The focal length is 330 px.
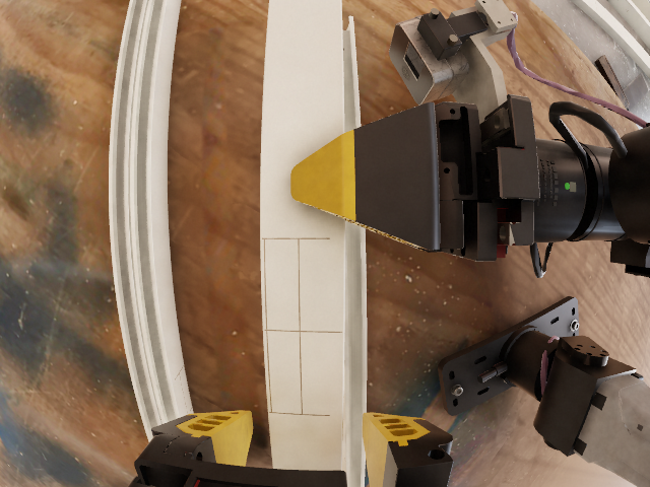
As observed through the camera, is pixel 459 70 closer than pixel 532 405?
Yes

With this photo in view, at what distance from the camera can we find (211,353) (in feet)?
0.899

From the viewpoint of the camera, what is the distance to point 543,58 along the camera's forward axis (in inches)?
12.02

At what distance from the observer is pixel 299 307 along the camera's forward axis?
6.14 inches

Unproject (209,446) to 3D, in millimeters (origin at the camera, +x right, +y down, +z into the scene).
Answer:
(-43, 77, 104)

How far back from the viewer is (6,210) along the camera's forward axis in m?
0.233

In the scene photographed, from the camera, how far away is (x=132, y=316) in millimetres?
236

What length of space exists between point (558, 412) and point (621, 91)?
0.505m

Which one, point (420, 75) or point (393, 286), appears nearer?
point (420, 75)

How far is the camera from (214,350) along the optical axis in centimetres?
27.4

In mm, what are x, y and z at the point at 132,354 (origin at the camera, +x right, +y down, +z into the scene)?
(-161, 93, 237)

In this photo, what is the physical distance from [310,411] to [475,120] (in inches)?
6.31

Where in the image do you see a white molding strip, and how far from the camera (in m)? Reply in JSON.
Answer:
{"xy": [155, 213], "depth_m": 0.232}

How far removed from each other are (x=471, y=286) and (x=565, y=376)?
13.2 cm

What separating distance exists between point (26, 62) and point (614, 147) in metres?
0.495

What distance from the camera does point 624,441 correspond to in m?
0.124

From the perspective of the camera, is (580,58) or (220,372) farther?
(580,58)

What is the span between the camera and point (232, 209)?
10.60 inches
